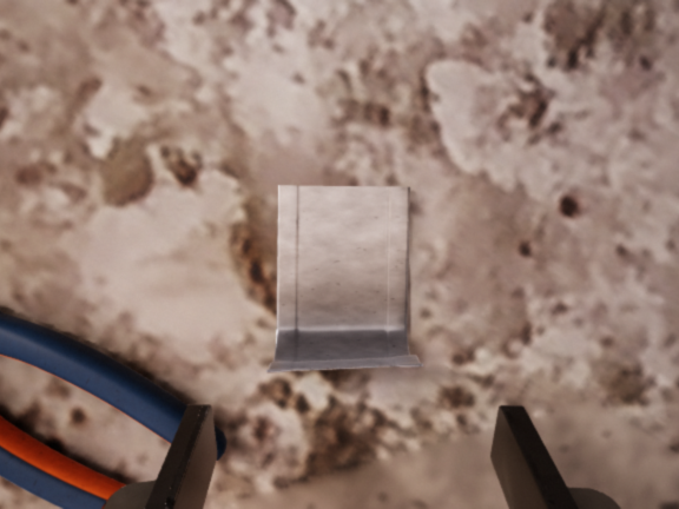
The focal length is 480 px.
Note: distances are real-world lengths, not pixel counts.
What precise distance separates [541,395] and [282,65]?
0.175 meters

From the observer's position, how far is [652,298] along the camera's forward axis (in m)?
0.205

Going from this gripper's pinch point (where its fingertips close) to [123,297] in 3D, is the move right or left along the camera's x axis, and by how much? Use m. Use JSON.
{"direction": "left", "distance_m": 0.094}

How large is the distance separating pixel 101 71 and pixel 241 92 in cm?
5.8

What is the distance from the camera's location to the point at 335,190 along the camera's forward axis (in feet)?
0.652

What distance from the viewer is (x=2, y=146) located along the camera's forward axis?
0.650 ft

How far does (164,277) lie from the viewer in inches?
7.88

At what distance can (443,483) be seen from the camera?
204mm

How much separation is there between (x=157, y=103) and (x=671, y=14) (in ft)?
0.710

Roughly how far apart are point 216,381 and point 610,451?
0.552 feet

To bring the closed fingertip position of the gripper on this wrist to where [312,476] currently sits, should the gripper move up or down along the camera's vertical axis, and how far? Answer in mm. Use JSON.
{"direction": "down", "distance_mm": 45}

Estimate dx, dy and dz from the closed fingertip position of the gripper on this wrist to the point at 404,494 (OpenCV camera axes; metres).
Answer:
(0.023, 0.052, 0.044)

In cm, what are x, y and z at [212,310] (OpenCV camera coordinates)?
(-5.3, 2.3, 20.1)

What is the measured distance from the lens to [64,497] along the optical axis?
183 mm

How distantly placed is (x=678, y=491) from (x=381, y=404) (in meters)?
0.131

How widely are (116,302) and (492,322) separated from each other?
157mm

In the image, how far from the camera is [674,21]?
0.203m

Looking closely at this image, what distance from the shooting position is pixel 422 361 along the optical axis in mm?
203

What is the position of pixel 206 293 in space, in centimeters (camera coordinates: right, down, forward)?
(-5.5, 1.6, 20.1)

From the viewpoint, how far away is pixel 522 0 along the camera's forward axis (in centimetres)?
20.2

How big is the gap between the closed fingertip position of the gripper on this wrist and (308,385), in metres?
0.046

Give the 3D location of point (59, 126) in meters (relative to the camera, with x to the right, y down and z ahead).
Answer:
(-0.116, -0.053, 0.198)
